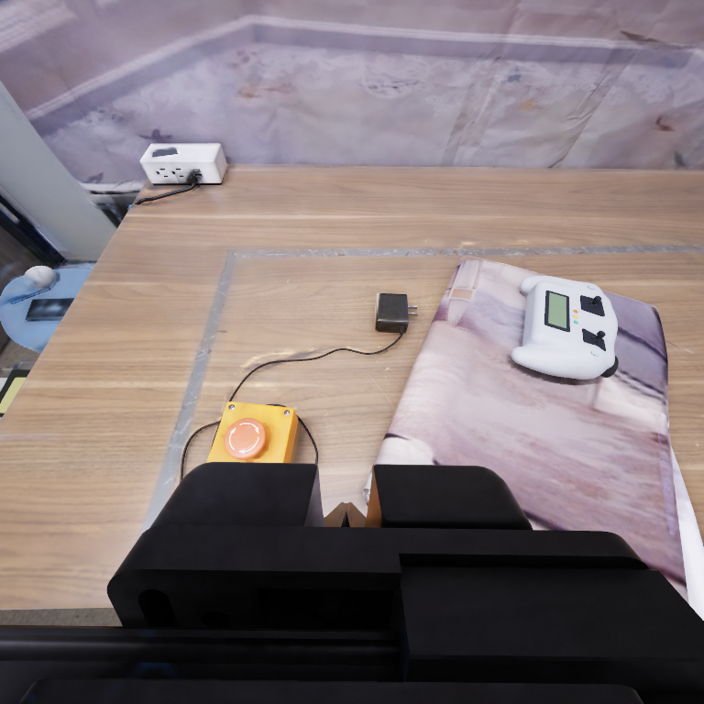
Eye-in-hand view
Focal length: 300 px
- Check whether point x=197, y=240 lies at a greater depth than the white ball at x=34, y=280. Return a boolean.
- False
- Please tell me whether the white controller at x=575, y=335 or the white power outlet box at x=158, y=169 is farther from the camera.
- The white power outlet box
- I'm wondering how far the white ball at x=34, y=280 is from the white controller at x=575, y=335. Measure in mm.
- 1581 mm
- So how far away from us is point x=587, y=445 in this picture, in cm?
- 33.0 cm
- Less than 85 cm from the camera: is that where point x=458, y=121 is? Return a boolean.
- True
